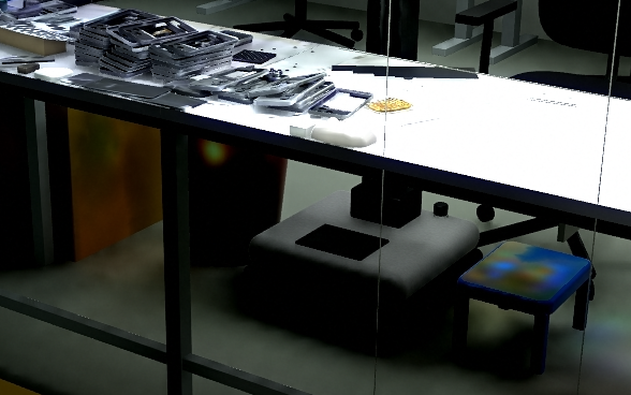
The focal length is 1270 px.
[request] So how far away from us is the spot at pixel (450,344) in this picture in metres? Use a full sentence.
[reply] From the look of it, the spot at pixel (450,344) is 3.2 meters from the camera.
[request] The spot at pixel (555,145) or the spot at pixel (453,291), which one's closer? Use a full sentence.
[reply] Of the spot at pixel (453,291) and the spot at pixel (555,145), the lower depth value goes to the spot at pixel (555,145).
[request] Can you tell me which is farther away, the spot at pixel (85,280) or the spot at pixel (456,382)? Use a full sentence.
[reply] Between the spot at pixel (85,280) and the spot at pixel (456,382), the one lying at greater depth is the spot at pixel (85,280).
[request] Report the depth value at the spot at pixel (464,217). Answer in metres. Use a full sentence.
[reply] The z-distance from the camera to the spot at pixel (464,217) is 4.0 meters.
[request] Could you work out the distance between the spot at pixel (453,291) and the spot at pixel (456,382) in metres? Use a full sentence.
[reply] The direct distance between the spot at pixel (453,291) and the spot at pixel (456,382) works out to 0.5 meters.
